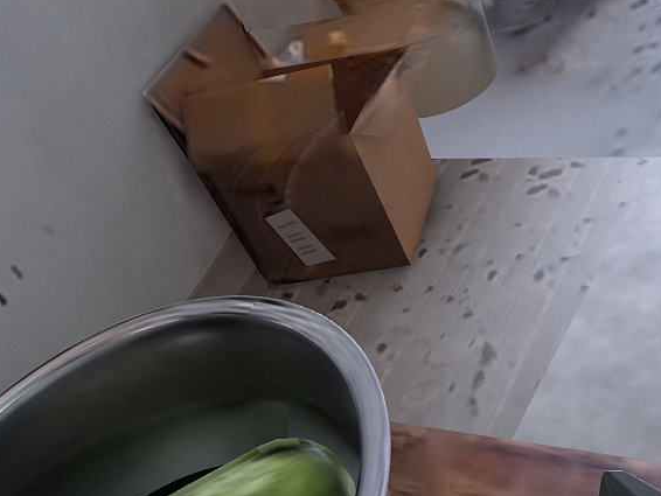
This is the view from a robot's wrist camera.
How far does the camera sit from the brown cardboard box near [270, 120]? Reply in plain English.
That's 1.71m.

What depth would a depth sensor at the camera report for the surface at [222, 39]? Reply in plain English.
Close to 1.89m.

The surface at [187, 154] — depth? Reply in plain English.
1.79m, roughly.

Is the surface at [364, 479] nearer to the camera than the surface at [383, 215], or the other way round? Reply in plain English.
The surface at [364, 479] is nearer.

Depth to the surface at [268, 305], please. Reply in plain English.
It's roughly 0.48m from the lens.

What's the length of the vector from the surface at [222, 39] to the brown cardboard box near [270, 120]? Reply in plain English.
Close to 0.27m.

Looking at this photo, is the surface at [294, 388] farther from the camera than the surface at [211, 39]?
no

